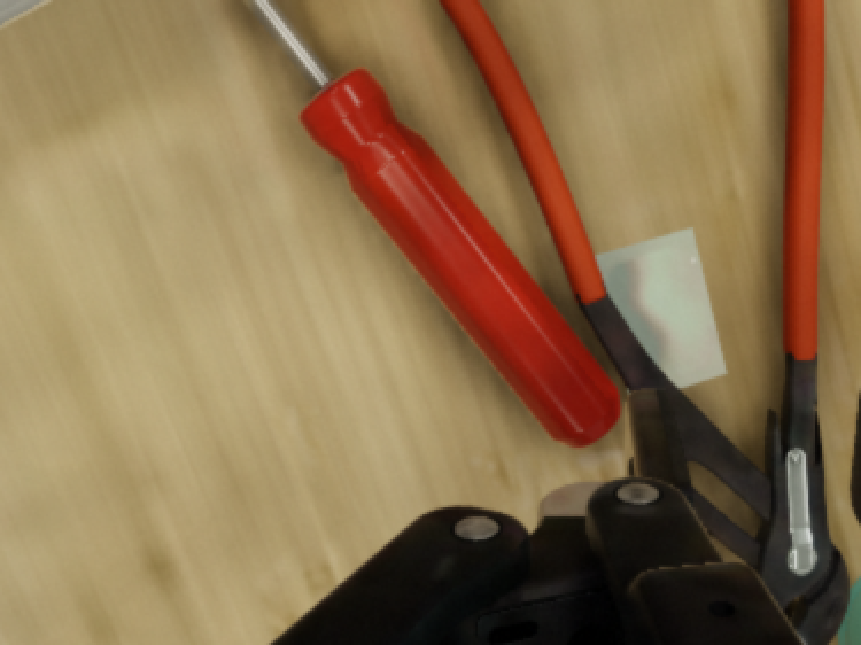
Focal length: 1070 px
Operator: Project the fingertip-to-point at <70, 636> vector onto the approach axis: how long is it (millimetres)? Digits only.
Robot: 120
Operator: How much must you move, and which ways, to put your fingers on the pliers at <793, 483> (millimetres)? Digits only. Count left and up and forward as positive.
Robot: [-41, -81, +147]
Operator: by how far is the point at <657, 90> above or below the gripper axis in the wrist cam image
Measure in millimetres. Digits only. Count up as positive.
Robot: +37
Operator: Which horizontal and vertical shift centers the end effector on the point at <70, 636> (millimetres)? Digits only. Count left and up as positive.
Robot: [+180, -118]
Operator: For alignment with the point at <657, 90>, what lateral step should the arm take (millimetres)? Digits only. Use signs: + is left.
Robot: +3
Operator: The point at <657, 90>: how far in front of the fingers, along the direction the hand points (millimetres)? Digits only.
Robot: 169
